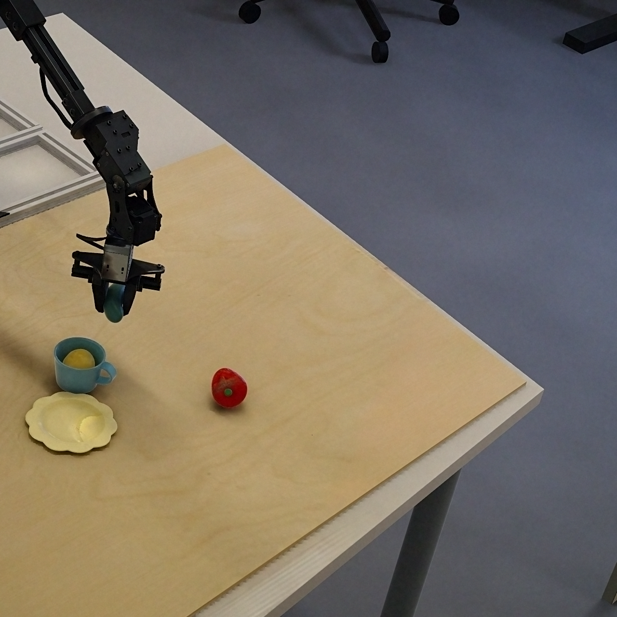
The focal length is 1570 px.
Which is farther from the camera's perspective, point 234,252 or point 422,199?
point 422,199

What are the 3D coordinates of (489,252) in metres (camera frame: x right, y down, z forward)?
(0.403, -0.124, 3.505)

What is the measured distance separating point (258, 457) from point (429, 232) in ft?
6.122

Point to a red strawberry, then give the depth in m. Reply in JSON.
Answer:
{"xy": [230, 396], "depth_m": 1.762}

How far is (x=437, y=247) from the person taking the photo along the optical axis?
3.485 m

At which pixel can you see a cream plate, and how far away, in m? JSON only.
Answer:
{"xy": [85, 417], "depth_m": 1.719}

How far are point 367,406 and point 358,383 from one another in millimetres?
40

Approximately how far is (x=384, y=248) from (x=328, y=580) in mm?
1019

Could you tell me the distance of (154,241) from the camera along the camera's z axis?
6.606 feet

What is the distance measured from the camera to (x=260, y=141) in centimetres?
370.7

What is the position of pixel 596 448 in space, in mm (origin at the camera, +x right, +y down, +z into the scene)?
(552, 268, 3023)

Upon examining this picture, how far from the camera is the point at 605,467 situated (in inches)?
117.36

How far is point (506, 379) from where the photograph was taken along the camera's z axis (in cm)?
191.7

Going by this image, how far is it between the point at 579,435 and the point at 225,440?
1452mm

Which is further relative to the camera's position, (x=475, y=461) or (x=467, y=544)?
(x=475, y=461)

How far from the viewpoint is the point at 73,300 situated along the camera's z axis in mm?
1885

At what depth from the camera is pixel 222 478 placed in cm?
168.4

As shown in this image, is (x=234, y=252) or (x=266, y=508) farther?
(x=234, y=252)

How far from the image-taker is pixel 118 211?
65.76 inches

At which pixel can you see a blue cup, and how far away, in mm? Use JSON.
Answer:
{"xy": [69, 379], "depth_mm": 1733}
